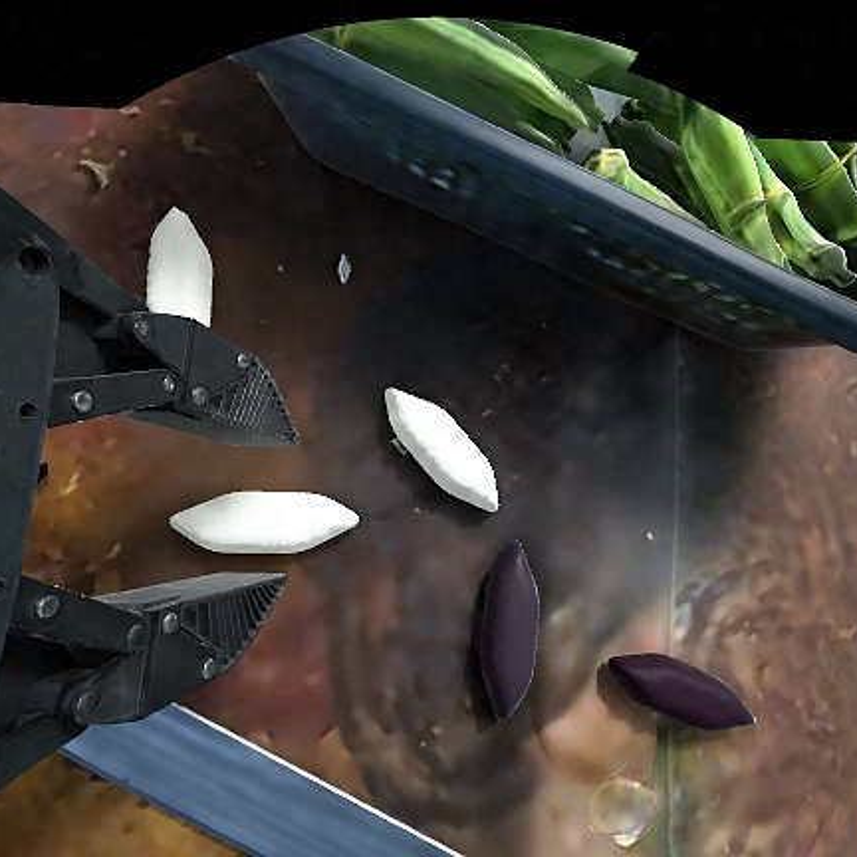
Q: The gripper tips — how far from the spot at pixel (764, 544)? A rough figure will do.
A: ~25cm
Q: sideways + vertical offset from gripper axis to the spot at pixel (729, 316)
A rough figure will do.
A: 20cm right / 9cm up
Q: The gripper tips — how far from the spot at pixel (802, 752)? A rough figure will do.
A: ~28cm
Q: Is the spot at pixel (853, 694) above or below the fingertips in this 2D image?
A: below
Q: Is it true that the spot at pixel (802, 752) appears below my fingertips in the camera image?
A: yes
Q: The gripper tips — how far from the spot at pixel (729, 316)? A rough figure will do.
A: ~23cm
